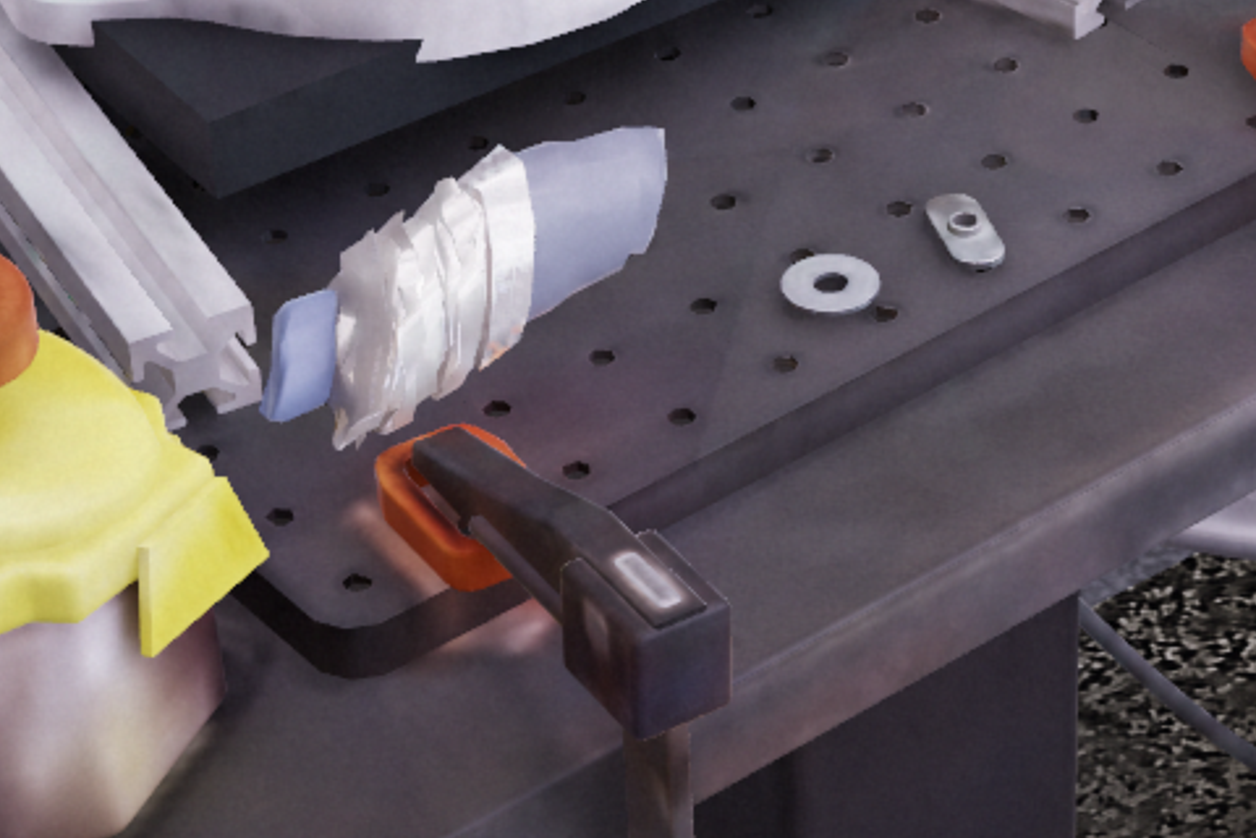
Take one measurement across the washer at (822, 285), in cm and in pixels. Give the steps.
Actual size ≈ 2.0 cm
Endpoints: (780, 285), (879, 285)
Apparent size = 879 − 780 = 99 px
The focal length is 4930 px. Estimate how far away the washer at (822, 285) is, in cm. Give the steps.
Depth = focal length × actual size ÷ apparent size = 4930 × 2.0 ÷ 99 = 99.6 cm
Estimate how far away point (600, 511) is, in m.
0.873
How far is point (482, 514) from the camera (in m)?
0.898
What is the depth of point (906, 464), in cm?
95.1
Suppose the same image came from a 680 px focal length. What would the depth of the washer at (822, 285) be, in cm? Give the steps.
Depth = focal length × actual size ÷ apparent size = 680 × 2.0 ÷ 99 = 13.7 cm
